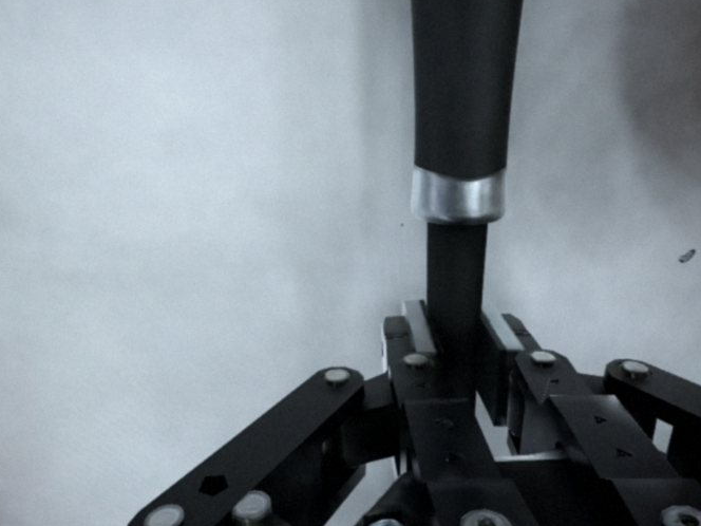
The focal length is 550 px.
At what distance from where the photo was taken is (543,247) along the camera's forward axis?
7.38 inches

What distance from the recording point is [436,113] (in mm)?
131

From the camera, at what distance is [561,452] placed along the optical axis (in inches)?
3.84

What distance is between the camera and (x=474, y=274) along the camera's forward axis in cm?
14.6

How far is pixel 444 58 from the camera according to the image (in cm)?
12.7

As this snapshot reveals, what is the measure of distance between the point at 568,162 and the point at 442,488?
0.133 metres

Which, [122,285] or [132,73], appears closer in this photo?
[132,73]

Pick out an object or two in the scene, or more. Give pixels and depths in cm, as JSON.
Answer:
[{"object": "black utensil", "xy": [472, 4], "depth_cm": 12.3}]

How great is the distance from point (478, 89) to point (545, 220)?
71 mm

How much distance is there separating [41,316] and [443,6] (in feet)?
0.547

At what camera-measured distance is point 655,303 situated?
19.4cm

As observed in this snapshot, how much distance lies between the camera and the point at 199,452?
0.702ft

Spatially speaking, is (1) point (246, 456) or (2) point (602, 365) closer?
(1) point (246, 456)

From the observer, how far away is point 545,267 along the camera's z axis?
0.622ft

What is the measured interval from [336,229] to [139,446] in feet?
0.380

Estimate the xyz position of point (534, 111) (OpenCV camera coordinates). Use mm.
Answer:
(57, -47, 173)

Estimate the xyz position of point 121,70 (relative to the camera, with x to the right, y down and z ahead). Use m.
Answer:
(-0.070, -0.059, 0.170)

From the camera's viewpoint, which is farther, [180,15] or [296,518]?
[180,15]
